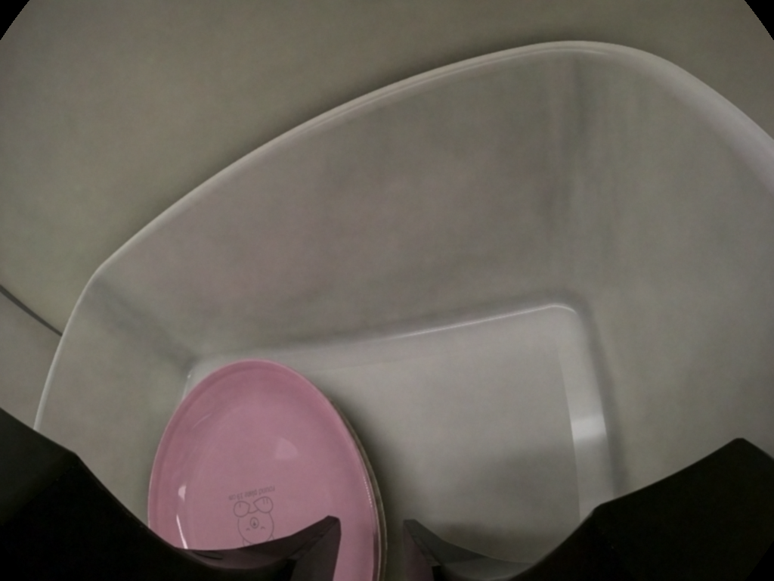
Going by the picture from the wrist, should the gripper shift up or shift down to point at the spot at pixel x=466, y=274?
Up

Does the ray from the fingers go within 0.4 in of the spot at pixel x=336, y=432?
Nope

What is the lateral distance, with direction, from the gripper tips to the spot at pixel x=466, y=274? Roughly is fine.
Right by 2 in

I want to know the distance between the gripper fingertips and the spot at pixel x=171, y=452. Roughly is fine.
7 in

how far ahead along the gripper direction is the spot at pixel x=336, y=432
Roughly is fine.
2 in

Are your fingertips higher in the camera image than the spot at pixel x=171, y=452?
Nope

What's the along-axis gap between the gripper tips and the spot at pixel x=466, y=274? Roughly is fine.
3 in

